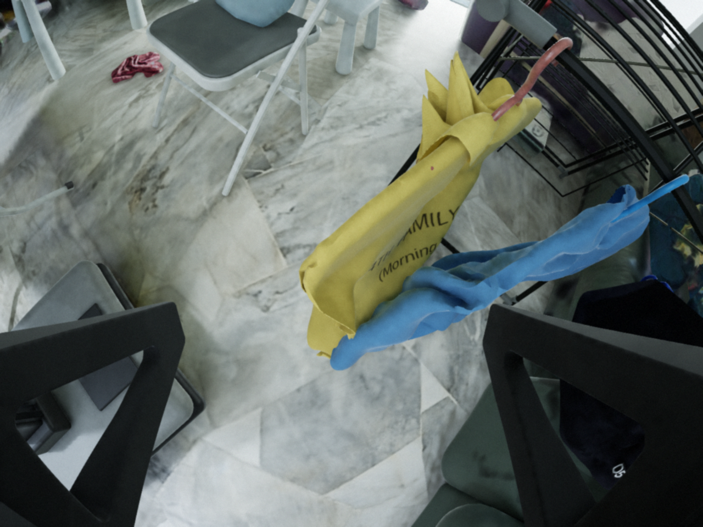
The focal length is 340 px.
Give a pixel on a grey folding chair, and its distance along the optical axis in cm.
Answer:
(210, 46), 62.1 cm

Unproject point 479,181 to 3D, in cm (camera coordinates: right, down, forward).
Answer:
(50.6, -32.4, 124.0)

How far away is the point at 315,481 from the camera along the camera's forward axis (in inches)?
30.97

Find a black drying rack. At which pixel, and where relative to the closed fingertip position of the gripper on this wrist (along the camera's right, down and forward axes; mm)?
(663, 164), offset (278, -104, 105)

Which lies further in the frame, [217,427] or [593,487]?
[217,427]

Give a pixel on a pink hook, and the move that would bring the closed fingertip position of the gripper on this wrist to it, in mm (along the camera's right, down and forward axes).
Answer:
[542, 65], offset (156, -173, 112)

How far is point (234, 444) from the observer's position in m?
0.768

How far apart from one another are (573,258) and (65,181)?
4.459 feet

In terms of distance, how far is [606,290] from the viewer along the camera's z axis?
18.28 inches

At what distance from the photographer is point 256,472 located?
0.758 metres

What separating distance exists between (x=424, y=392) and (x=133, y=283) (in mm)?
907

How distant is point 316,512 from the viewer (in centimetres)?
75.6

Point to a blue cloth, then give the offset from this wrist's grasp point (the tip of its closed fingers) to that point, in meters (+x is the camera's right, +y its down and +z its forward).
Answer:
(464, 283), offset (0.109, 0.001, 0.206)

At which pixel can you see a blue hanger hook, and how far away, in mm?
(676, 180), 189 mm

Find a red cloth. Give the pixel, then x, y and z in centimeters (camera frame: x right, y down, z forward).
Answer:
(149,64), at (-82.2, -80.8, 103.0)

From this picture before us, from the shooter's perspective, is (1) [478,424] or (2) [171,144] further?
(2) [171,144]

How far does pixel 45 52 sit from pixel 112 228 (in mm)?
923

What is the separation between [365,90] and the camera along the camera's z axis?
1.247 metres

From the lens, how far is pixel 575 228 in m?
0.254

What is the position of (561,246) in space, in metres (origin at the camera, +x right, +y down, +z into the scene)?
(0.180, -0.015, 0.251)

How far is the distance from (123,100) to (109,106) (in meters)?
0.060

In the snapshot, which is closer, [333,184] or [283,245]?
[283,245]

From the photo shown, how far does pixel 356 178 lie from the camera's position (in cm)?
110.1
